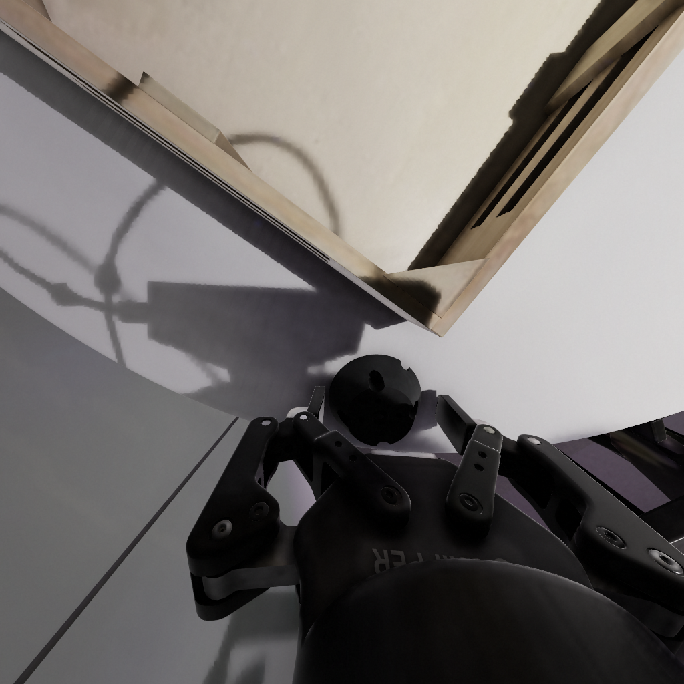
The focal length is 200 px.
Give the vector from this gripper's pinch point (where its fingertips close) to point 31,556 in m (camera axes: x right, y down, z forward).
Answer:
(-0.433, 0.237, 0.095)

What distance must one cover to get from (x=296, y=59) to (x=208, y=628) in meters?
0.75

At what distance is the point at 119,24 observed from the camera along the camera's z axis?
0.344ft

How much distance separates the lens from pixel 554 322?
0.15 meters

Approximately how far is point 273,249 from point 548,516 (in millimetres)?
197

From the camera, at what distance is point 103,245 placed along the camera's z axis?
0.13m

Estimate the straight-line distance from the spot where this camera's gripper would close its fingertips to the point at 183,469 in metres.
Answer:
0.55

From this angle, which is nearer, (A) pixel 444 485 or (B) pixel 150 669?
(A) pixel 444 485

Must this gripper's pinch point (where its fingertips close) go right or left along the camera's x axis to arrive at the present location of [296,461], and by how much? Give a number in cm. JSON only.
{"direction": "left", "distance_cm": 5.4}

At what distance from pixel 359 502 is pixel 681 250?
256 millimetres

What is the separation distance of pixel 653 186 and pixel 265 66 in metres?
0.24

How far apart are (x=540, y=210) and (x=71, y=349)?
69.7 cm

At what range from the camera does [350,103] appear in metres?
0.11

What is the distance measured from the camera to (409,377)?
0.482 ft

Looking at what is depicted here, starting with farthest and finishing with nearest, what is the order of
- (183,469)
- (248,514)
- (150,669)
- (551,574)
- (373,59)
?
(183,469)
(150,669)
(373,59)
(248,514)
(551,574)

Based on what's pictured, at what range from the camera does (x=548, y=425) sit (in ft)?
0.55

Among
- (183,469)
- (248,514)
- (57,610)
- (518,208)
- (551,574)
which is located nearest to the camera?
(551,574)

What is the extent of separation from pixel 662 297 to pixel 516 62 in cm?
18.0

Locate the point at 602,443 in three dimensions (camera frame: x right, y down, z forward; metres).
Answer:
(0.408, 0.159, 0.315)

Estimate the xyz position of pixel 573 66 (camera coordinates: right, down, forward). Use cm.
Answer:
(12.5, -14.8, 10.8)

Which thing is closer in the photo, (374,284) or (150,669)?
(374,284)

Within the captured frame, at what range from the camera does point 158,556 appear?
0.36 meters

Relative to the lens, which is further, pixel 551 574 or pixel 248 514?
pixel 248 514

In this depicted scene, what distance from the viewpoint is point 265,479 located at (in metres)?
0.10

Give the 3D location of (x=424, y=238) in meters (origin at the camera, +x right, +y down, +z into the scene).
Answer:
(0.053, -0.067, 0.130)

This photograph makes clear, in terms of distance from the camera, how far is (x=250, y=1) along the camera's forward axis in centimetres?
10.2

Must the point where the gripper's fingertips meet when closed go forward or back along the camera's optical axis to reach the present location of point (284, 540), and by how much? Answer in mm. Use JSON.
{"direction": "back", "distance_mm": 104}
